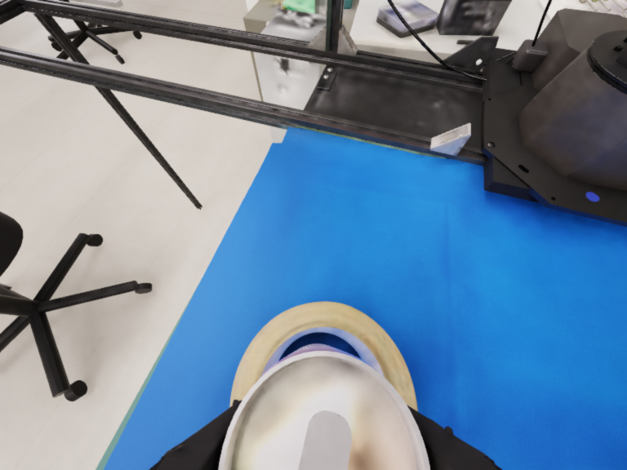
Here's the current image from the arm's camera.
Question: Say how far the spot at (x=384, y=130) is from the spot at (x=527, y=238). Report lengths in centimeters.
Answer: About 19.4 cm.

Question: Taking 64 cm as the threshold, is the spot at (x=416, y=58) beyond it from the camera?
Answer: No.

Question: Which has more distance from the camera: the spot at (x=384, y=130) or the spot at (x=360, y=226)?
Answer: The spot at (x=384, y=130).

